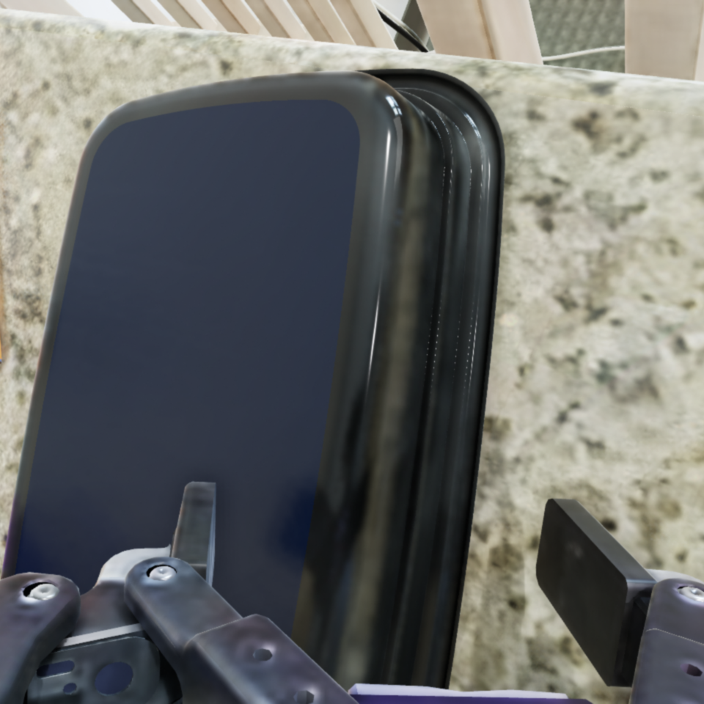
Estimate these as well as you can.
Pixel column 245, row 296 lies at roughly 18.7 cm from the camera.
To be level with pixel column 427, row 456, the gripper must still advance 1.8 cm.
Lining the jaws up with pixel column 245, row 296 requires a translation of 3.2 cm left and 4.9 cm up.
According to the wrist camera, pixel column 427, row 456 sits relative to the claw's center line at 0.8 cm up.
